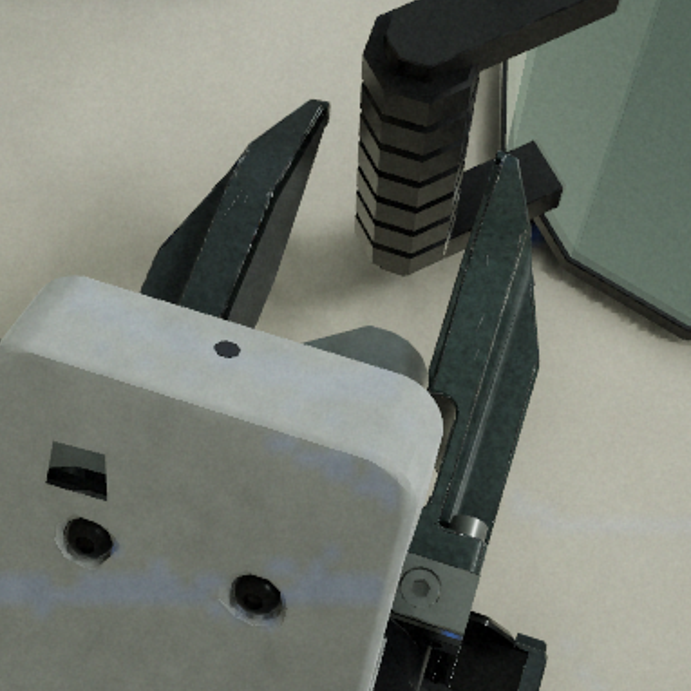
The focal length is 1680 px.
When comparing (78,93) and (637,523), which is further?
(78,93)

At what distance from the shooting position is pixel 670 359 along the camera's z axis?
1.127 feet

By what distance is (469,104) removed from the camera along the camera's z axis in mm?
272

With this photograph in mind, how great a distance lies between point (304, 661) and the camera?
0.190 m

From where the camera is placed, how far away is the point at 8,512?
19.0 cm

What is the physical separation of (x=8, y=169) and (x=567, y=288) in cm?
12.1

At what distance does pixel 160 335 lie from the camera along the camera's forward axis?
18.1 cm

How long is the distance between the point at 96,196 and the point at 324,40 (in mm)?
62

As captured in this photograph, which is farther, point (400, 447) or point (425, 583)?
point (425, 583)

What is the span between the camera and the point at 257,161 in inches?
10.87

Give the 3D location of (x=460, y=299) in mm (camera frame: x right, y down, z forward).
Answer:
(18, -7, 263)

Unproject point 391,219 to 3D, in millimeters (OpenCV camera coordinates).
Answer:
(8, -23, 304)

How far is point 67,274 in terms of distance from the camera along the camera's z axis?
348 millimetres

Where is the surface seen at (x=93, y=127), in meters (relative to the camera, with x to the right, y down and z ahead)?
(-0.055, -0.047, 0.361)

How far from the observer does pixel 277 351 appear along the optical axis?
0.183 m

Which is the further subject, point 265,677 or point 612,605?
point 612,605

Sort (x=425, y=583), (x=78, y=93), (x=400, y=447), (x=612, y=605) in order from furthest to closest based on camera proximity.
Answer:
(x=78, y=93) > (x=612, y=605) > (x=425, y=583) > (x=400, y=447)

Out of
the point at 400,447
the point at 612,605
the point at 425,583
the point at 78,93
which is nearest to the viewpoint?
the point at 400,447

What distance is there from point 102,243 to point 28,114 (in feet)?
0.117

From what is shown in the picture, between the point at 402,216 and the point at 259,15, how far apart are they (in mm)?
92

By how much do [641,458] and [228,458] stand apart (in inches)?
6.86

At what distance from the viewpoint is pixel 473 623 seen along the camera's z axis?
0.259 metres

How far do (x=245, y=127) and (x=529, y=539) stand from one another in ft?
0.351
